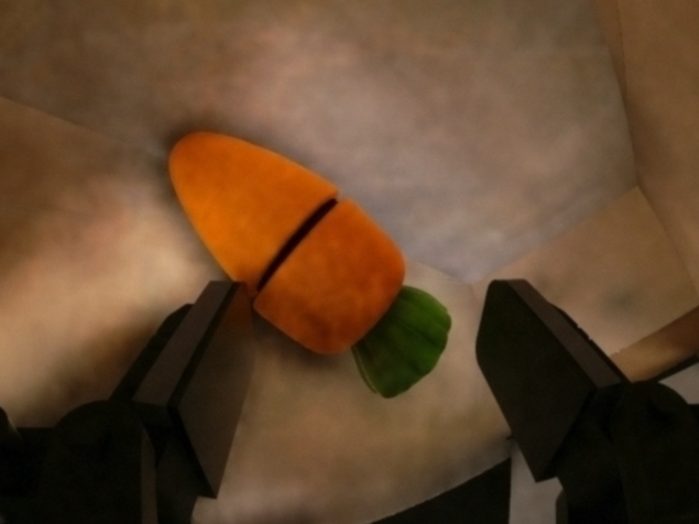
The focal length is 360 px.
The camera sees the surface at column 590, row 290 at a depth of 171 mm.
A straight line from the surface at column 590, row 290 to the surface at column 343, row 106 would be 168 mm long.
The estimated depth of the surface at column 33, row 271 from the camera is 56 mm.
From the viewpoint of this photo, the surface at column 343, row 106 is 96 mm away.
In camera coordinates, the surface at column 481, row 186 has a depth of 139 mm.
From the camera's viewpoint, the farther of the surface at column 31, row 159 and the surface at column 512, row 106 is the surface at column 512, row 106.
The camera is separated from the surface at column 689, row 155 by 71 mm.
